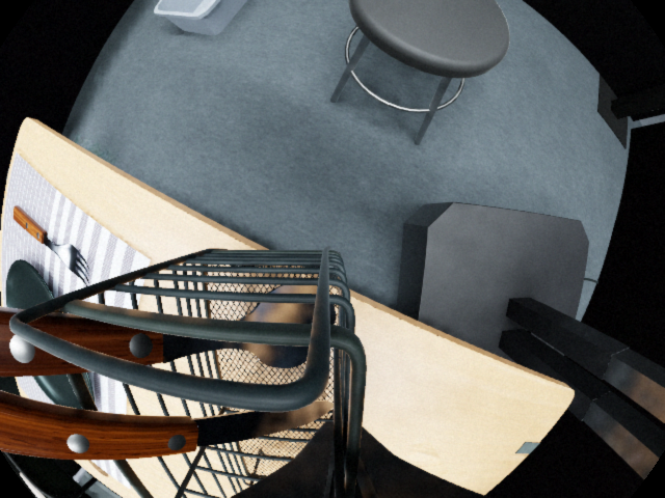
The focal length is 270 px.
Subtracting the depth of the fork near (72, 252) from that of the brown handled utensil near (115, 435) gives -121 mm.
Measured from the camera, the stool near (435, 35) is 338 mm away.
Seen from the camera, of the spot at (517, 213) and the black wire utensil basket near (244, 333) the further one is the spot at (517, 213).
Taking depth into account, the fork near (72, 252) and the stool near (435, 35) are 592 mm apart.
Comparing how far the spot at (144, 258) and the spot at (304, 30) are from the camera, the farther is the spot at (304, 30).
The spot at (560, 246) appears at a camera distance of 573 mm.
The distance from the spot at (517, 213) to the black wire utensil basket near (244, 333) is 719 mm.
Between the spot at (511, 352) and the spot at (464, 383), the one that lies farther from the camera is the spot at (511, 352).
